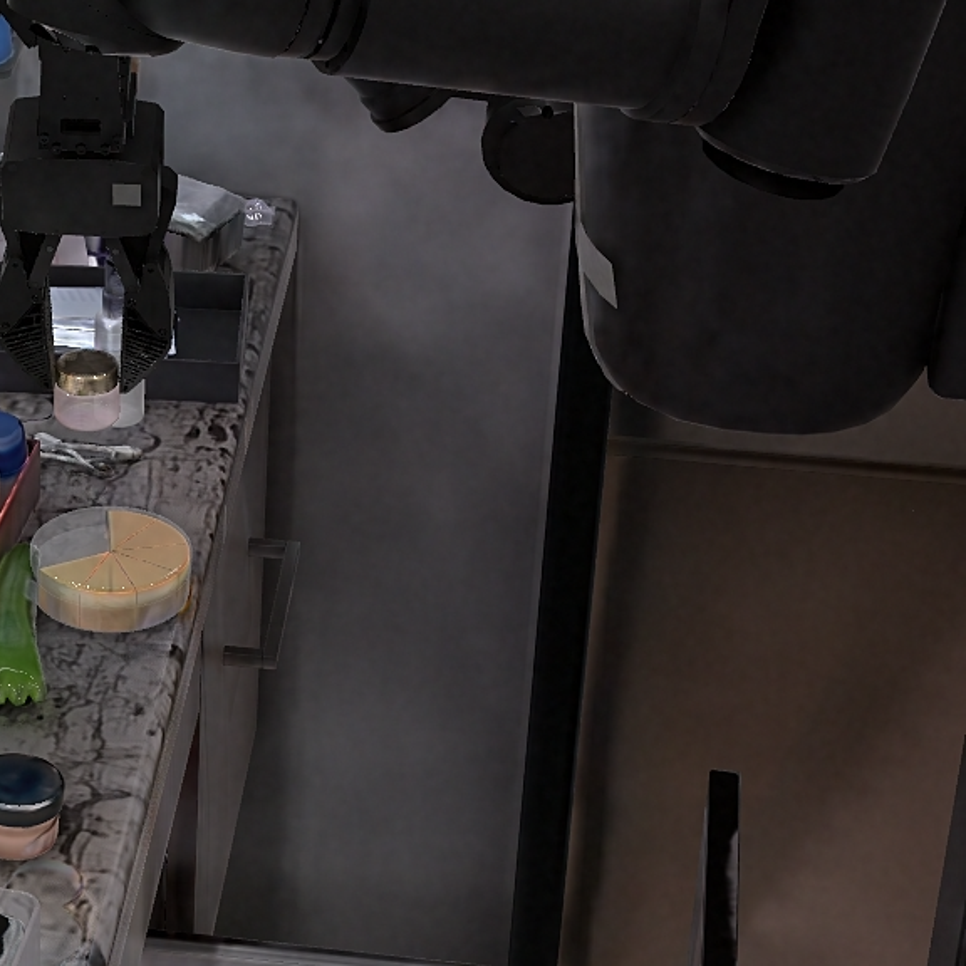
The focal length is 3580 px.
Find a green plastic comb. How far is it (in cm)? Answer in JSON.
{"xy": [12, 624], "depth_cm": 185.9}
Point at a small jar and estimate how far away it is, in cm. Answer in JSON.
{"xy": [96, 420], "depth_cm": 191.1}
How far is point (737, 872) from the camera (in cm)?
200.1
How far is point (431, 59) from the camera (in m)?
1.421
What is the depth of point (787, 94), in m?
1.470
